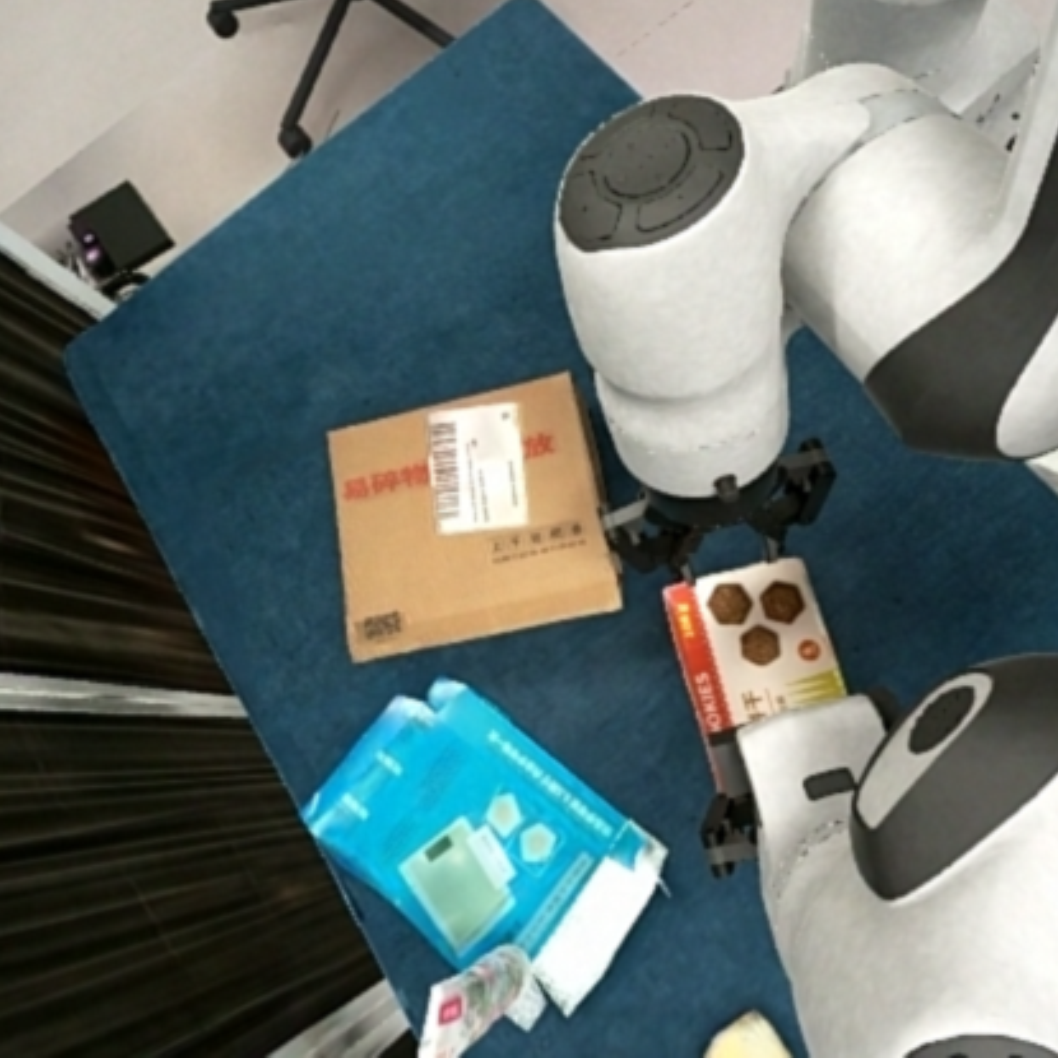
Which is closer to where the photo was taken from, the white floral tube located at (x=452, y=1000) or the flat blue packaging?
The white floral tube
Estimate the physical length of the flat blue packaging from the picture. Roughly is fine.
24 cm
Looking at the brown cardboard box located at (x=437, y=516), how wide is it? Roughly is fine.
21 cm
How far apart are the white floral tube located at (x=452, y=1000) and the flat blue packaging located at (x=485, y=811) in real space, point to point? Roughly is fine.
17 cm
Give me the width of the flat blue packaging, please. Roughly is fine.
16 cm
